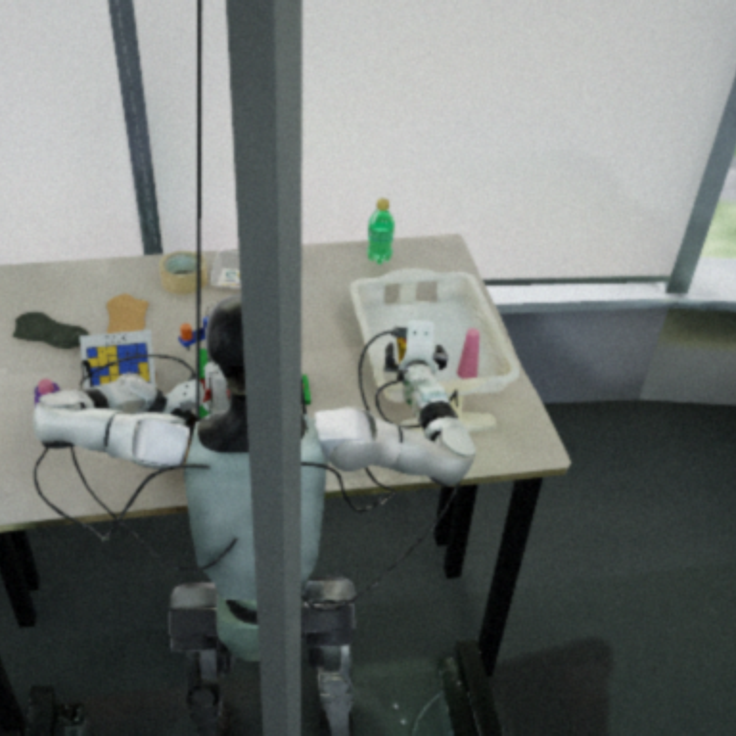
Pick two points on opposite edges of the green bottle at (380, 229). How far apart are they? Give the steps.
True span: about 13.1 cm
Opposite edges: (378, 264), (382, 210)
Span in pixels = sqrt((382 - 378)^2 + (264 - 210)^2) = 54 px
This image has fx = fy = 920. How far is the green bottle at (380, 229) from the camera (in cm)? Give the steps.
Depth = focal length * true span / span in pixels = 920 * 13.1 / 54 = 223.2 cm
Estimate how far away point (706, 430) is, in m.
2.888
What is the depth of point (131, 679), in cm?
220.2
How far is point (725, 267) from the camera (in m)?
2.795
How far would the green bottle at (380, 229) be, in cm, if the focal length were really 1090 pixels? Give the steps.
Depth = focal length * true span / span in pixels = 1090 * 13.1 / 54 = 264.4 cm
